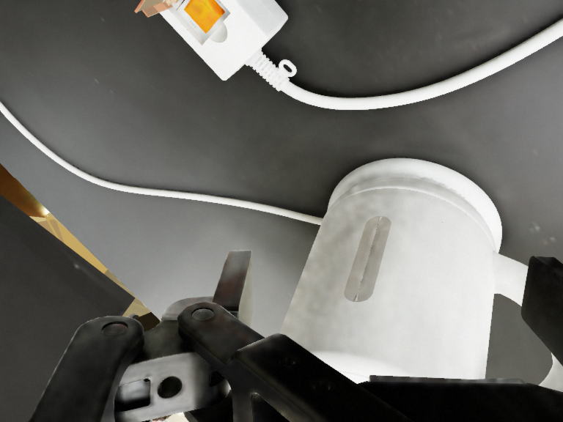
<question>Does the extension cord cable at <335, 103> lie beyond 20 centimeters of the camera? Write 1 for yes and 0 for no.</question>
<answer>1</answer>
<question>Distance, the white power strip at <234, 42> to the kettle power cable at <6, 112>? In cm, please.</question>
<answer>30.1 centimeters</answer>
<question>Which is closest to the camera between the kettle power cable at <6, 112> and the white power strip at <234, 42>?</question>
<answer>the white power strip</answer>
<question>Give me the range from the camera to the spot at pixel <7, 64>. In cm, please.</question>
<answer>45.5 centimeters</answer>
